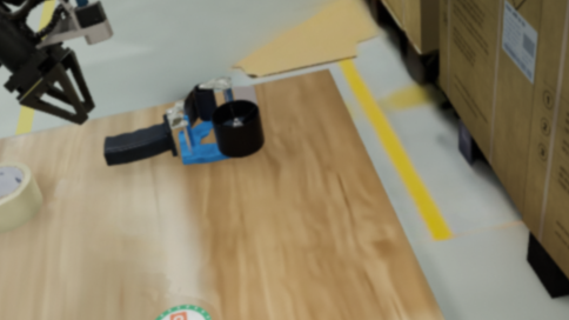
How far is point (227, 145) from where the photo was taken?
0.979 meters

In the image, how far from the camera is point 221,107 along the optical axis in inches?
39.64

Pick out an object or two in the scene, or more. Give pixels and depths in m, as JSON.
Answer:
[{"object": "cream tape roll", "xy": [8, 182], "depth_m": 1.005}]

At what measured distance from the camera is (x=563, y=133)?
1423mm

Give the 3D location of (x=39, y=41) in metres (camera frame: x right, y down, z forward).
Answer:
(-0.299, -0.144, 0.843)

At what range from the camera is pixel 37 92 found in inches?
33.01

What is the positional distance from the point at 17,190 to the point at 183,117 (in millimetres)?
251

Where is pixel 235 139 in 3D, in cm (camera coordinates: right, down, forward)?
(-6.9, -2.8, 96.9)

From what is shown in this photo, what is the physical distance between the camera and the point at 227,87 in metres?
1.040

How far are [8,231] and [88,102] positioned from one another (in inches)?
8.33

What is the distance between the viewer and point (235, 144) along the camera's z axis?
974mm

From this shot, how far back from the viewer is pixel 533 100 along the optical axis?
150.8 centimetres

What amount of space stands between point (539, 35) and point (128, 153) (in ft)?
2.838

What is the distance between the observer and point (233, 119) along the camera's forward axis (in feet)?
3.305
